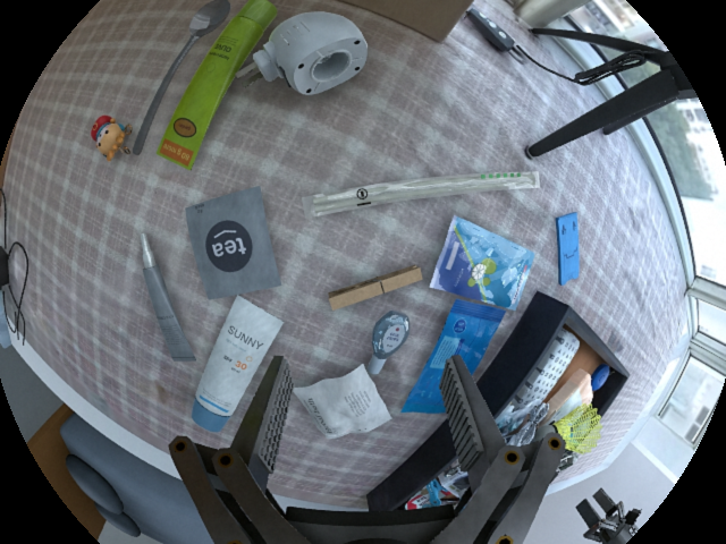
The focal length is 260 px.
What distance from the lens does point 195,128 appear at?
0.488ft

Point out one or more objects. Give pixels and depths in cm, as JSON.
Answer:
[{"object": "wrapped chopsticks", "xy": [386, 195], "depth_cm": 18.2}, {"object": "figure keychain", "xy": [104, 138], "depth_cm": 11.9}, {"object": "tripod", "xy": [598, 118], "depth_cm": 12.1}, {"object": "blue packet", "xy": [467, 255], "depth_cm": 19.9}, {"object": "grey tea sachet", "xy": [239, 252], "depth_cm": 17.7}, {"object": "white packet", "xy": [336, 401], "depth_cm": 19.8}]

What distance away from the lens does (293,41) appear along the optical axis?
0.352 feet

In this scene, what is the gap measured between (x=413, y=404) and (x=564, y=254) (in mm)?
223

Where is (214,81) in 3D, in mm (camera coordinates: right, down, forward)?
(-110, -141, 134)

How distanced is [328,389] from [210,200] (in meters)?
0.180

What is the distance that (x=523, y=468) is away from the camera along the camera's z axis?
6.1cm

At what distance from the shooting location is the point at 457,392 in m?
0.101

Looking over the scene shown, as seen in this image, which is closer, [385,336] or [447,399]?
[447,399]

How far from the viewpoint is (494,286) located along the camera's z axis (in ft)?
0.694

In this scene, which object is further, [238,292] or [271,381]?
[238,292]

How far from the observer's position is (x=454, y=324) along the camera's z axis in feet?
0.686

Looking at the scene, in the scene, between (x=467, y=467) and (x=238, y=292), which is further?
(x=238, y=292)

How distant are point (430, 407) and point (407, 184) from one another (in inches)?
8.55

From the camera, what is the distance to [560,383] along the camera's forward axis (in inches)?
10.74

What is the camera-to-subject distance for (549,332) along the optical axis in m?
0.190

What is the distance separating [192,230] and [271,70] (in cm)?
13.1

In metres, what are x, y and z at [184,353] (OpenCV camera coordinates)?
(-0.166, 0.076, 0.195)
